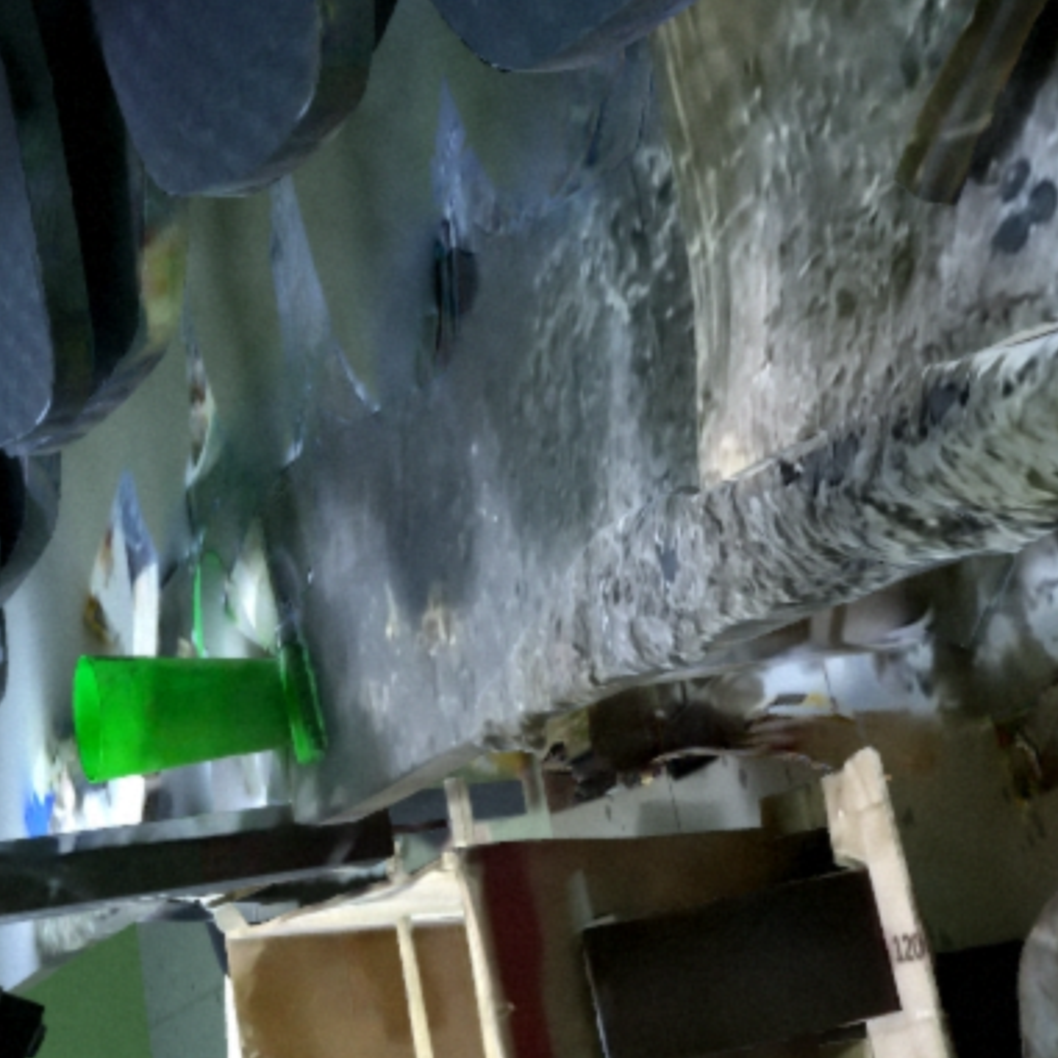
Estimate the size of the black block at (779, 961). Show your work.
Real size ≈ 15.2 cm
Edge pixels: (594, 1005), (885, 937)
Size in pixels = √((885 - 594)² + (1005 - 937)²) = 299 px
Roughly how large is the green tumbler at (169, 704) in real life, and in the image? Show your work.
Real size ≈ 12.3 cm
Edge pixels: (75, 722), (283, 684)
Size in pixels = √((283 - 75)² + (722 - 684)²) = 211 px
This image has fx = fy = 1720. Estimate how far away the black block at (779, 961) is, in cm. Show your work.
Distance = focal length × real size / size in pixels = 1720 × 15.2 / 299 = 87.4 cm
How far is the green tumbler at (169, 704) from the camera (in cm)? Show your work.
Distance = focal length × real size / size in pixels = 1720 × 12.3 / 211 = 100.3 cm
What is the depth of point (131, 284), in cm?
33.3
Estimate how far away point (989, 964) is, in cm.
120.8
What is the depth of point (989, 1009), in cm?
119.4
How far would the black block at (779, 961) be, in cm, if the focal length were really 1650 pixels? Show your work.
Distance = focal length × real size / size in pixels = 1650 × 15.2 / 299 = 83.9 cm
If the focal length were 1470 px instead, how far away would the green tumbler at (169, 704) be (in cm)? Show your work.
Distance = focal length × real size / size in pixels = 1470 × 12.3 / 211 = 85.7 cm
